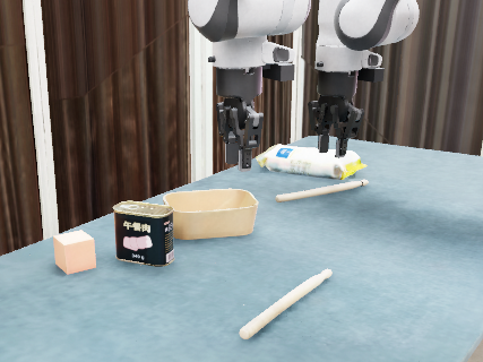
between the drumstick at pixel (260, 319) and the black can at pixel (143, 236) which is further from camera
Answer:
The black can is farther.
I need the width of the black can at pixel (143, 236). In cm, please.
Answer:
The black can at pixel (143, 236): about 9.5 centimetres.
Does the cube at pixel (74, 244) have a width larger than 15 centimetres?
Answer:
No.
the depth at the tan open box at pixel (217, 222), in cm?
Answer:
About 111.2 centimetres from the camera.
